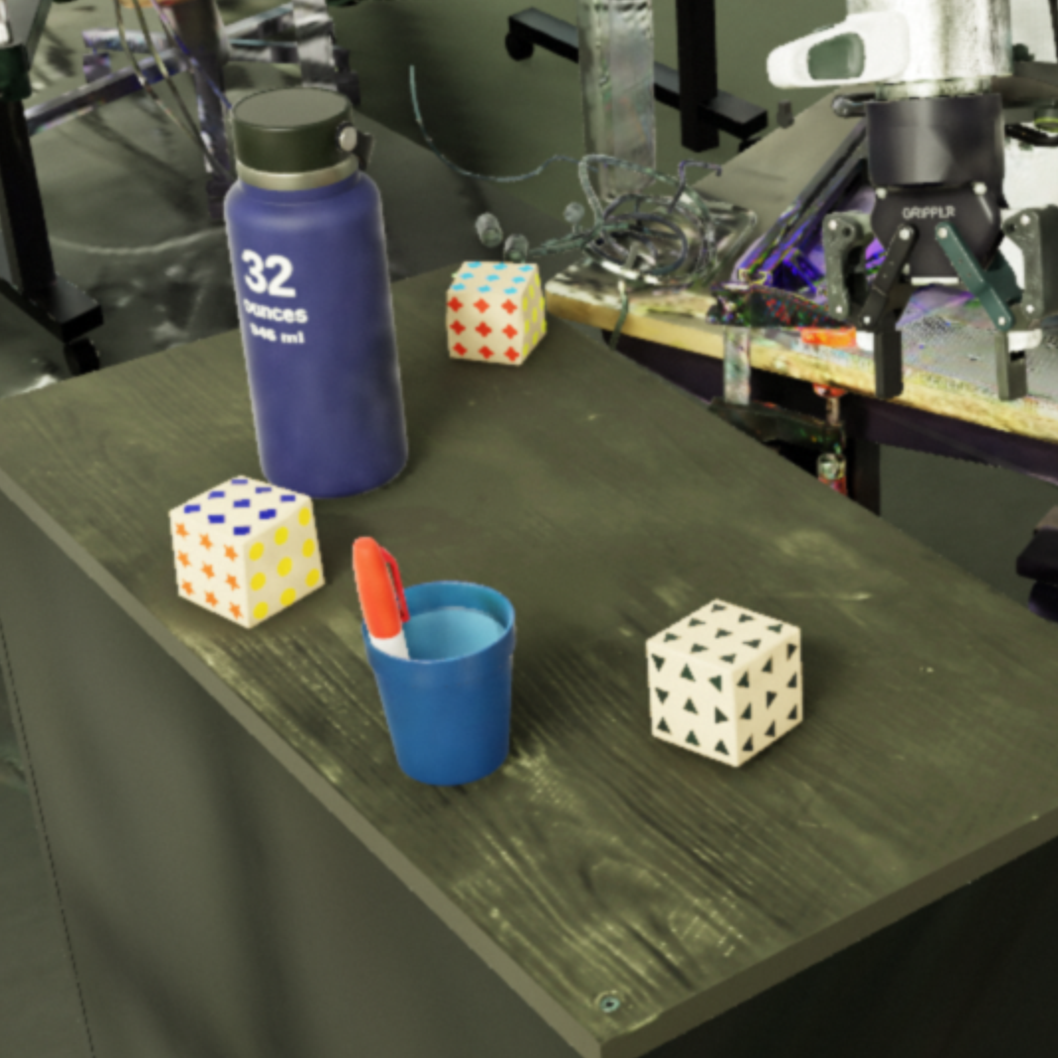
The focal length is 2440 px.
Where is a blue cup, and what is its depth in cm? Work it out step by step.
Pixel: (454, 714)
Edges: (438, 582), (438, 786)
Apparent size = 786 - 582 = 204 px
True size ~ 10.4 cm
Distance = focal length * true size / apparent size = 2440 * 10.4 / 204 = 124.4 cm
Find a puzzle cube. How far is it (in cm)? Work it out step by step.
Pixel: (706, 674)
Edges: (721, 602), (727, 762)
Apparent size = sqrt((727 - 721)**2 + (762 - 602)**2) = 160 px
True size ~ 8.8 cm
Distance = focal length * true size / apparent size = 2440 * 8.8 / 160 = 134.2 cm
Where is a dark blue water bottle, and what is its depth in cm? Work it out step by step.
Pixel: (343, 327)
Edges: (298, 172), (334, 499)
Apparent size = sqrt((334 - 298)**2 + (499 - 172)**2) = 329 px
True size ~ 20.4 cm
Distance = focal length * true size / apparent size = 2440 * 20.4 / 329 = 151.3 cm
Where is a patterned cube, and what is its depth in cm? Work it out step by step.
Pixel: (264, 545)
Edges: (174, 562), (316, 540)
Apparent size = sqrt((316 - 174)**2 + (562 - 540)**2) = 144 px
True size ~ 7.9 cm
Distance = focal length * true size / apparent size = 2440 * 7.9 / 144 = 133.9 cm
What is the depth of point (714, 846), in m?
1.195
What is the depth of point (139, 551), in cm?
143.0
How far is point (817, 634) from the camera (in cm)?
135.9
